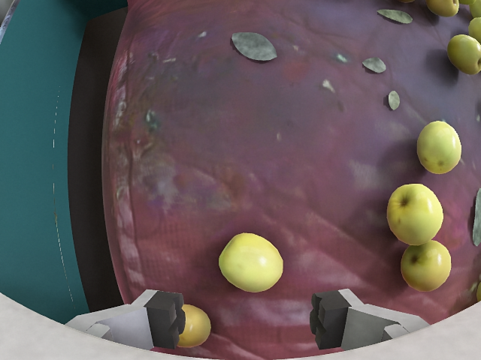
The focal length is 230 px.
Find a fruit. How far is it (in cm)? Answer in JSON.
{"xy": [246, 252], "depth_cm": 10.6}
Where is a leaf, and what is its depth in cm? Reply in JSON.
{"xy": [387, 13], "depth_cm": 13.0}
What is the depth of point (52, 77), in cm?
15.4
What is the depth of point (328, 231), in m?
0.132
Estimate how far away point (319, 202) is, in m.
0.134
